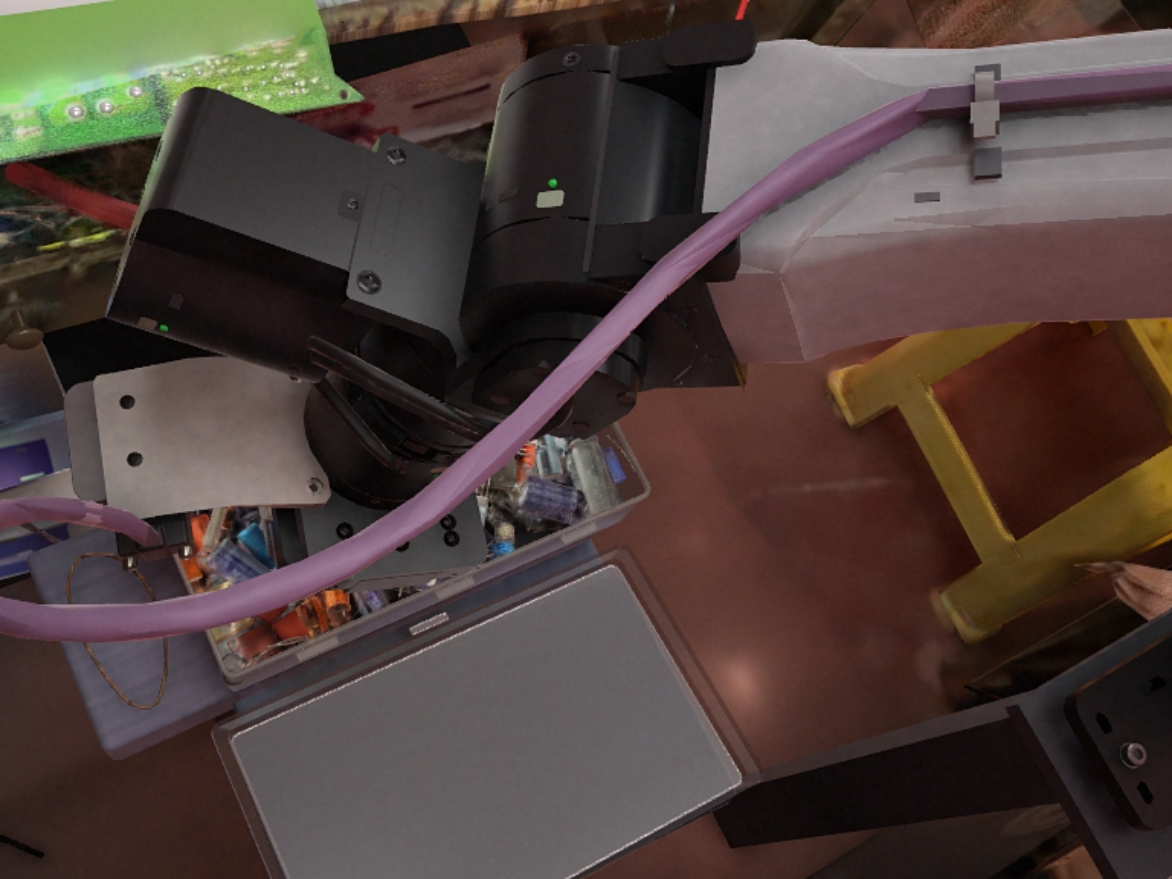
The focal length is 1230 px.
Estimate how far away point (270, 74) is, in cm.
50.5
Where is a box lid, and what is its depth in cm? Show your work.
Pixel: (486, 701)
Endpoints: (265, 867), (695, 655)
Apparent span = sqrt((695 - 265)**2 + (867 - 655)**2) = 479 px
Real span ~ 20.3 cm
Distance = focal length * real span / apparent span = 1230 * 20.3 / 479 = 52.1 cm
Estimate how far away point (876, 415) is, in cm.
143.8
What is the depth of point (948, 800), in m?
0.845
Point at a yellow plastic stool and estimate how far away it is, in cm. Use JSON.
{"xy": [1049, 563], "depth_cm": 127.2}
